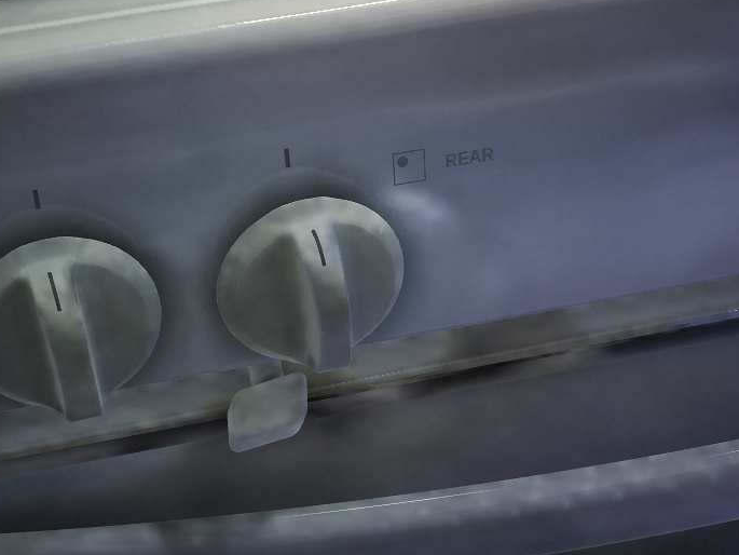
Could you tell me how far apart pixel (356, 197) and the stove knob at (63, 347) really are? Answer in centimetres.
9.9
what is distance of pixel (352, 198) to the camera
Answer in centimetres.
51.9
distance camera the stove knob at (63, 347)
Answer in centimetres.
48.3
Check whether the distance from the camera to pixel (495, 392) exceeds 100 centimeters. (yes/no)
no
